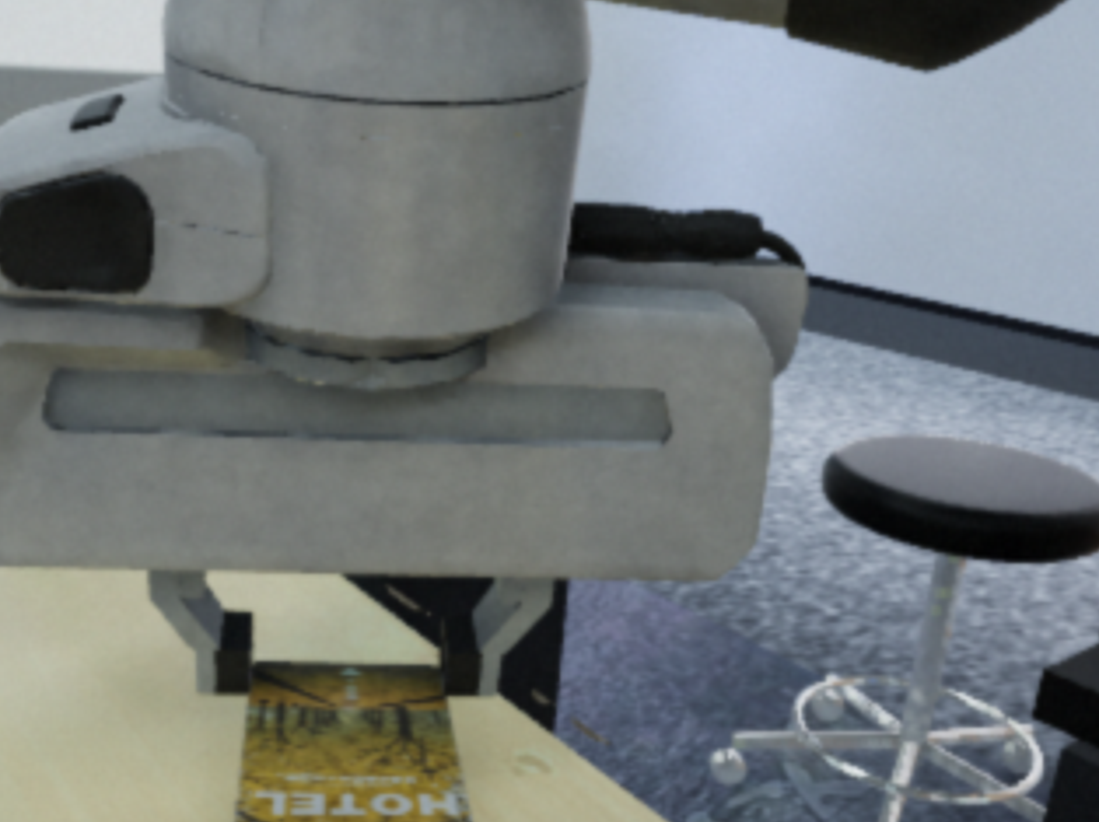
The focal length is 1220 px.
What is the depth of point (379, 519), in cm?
29.2
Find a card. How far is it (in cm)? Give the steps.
Position in the image: (330, 750)
Edge pixels: (241, 750), (457, 750)
Size in pixels = 457 - 241 = 216 px
Real size ~ 5.4 cm
Distance = focal length * real size / size in pixels = 1220 * 5.4 / 216 = 30.5 cm
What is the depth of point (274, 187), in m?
0.228
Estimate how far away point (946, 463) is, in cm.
151.4
